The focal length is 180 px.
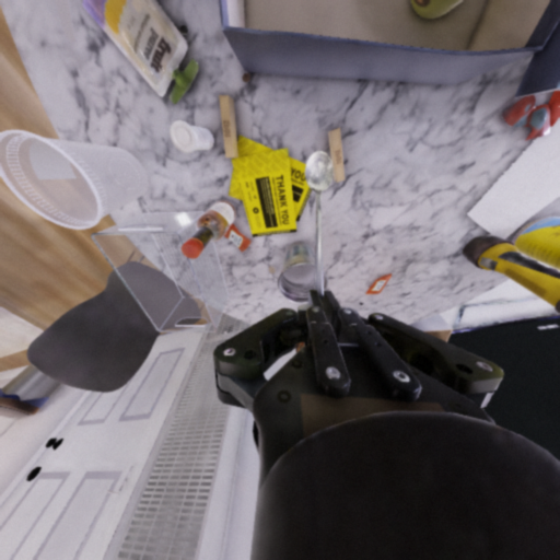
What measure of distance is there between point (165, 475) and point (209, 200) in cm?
115.7

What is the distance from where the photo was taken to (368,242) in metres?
0.419

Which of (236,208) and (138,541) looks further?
(138,541)

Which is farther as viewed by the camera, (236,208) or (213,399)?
(213,399)

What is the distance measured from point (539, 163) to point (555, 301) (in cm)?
23.9

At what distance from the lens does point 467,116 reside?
287mm

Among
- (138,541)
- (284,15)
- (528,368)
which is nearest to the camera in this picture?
(284,15)

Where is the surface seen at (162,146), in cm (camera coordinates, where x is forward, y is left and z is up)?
(32.4, 21.0, 23.9)

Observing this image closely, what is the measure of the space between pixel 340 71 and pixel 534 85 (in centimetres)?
20.3

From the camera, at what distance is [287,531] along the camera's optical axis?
1.22 inches

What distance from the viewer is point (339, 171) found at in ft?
1.034

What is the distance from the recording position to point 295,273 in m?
0.433

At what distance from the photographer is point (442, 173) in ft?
1.094

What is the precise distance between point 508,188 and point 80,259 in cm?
220.3

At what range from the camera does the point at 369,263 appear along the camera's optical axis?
45.1 centimetres

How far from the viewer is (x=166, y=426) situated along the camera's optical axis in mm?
1108

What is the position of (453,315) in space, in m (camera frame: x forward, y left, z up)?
(0.736, -0.703, -0.144)
